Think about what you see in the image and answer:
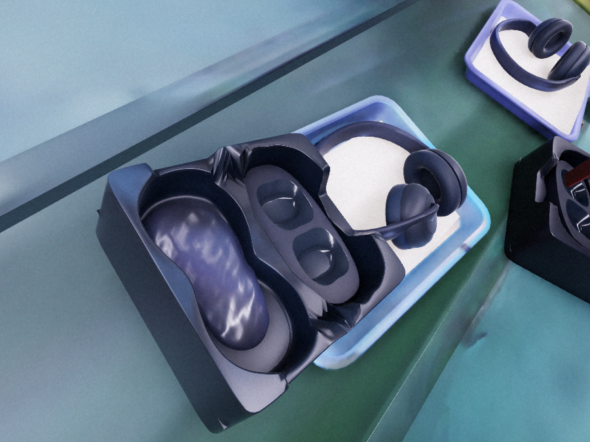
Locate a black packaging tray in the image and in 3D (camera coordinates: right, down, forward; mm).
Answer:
(540, 220), at (332, 0, 459)

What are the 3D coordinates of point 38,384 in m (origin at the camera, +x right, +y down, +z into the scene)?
(-0.213, 0.136, 0.336)

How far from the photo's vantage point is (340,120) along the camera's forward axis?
0.493m

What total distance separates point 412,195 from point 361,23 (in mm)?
410

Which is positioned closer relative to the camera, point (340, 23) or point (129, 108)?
point (129, 108)

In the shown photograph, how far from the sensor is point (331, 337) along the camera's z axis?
29.5 cm

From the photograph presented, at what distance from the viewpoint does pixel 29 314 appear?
35.4cm

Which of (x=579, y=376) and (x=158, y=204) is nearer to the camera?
(x=158, y=204)

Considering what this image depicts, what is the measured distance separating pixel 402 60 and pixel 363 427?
1.876ft

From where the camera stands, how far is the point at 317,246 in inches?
15.03

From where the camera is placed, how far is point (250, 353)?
29.8 centimetres

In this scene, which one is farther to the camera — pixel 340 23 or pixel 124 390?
pixel 340 23

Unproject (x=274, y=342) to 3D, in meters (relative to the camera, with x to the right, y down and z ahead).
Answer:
(-0.015, 0.101, 0.312)

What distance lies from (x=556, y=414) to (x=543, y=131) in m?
0.476

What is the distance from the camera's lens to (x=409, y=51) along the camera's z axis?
0.639 m

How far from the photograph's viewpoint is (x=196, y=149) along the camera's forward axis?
1.499 ft

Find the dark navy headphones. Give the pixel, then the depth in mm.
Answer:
(436, 193), 473 mm

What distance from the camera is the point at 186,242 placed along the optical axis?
1.008 ft

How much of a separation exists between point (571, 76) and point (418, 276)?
0.585 metres
